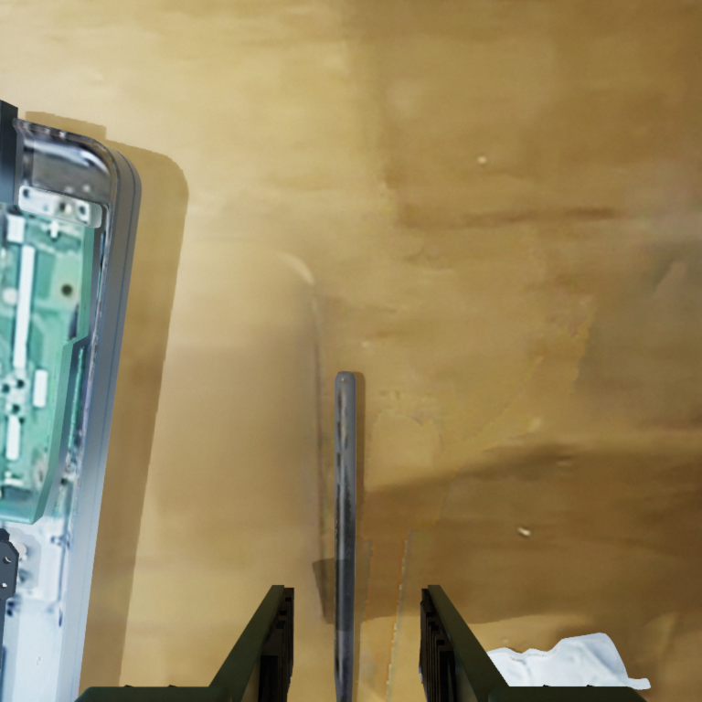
Work out how far the long thin dark rod at (x=344, y=513) is from pixel (x=586, y=651). Tell me briefly. -> Approximately 102 millimeters.
Say the depth of the long thin dark rod at (x=344, y=513). Answer in a sentence. -> Its depth is about 175 millimeters.
How far would I have to move to get from pixel (x=33, y=348) to pixel (x=11, y=342) in a straight line? Tell me briefly. -> approx 6 millimeters
Are the camera and pixel (x=586, y=651) less than 300 millimeters apart? Answer yes or no. -> Yes
How far is pixel (x=39, y=490) from me, looking through this camera? Answer in a sentence. -> It's about 156 millimeters away.
How far away does pixel (x=33, y=348) sit from the point where this was shot? Answer in a sentence. -> I'd estimate 149 millimeters.
